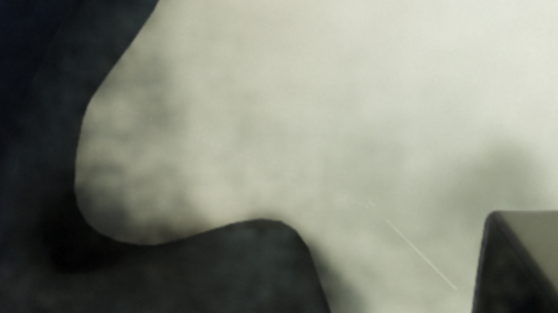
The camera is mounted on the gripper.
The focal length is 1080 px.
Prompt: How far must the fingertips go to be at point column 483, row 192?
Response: 61 mm

